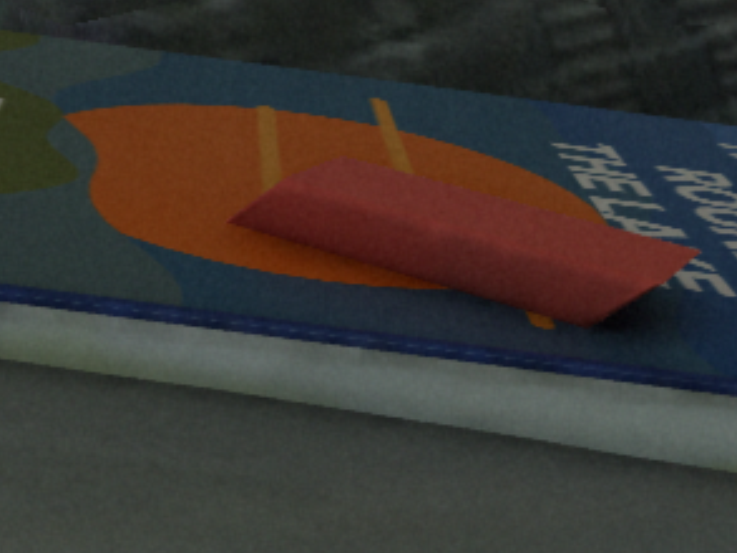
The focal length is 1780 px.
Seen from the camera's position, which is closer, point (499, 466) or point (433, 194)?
point (499, 466)

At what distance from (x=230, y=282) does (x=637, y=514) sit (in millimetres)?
62

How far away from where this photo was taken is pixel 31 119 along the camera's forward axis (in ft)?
1.035

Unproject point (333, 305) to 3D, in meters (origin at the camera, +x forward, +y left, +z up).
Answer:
(0.243, 0.005, -0.004)

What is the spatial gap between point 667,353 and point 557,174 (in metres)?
0.094

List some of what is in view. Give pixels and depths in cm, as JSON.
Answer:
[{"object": "eraser", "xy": [451, 227], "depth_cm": 25.5}]

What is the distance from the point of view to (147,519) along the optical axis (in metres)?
0.208

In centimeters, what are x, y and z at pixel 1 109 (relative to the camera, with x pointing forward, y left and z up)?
(31.9, 6.7, 3.0)

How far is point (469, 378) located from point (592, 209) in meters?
0.081

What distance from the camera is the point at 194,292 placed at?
0.784 feet

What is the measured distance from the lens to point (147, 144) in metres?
0.311

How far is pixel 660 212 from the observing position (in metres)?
0.318

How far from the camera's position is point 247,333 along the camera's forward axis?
23.4cm

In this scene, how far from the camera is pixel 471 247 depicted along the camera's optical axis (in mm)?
253

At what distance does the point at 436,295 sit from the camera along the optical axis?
254mm

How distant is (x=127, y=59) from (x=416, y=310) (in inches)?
6.00

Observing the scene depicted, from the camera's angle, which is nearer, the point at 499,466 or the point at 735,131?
the point at 499,466
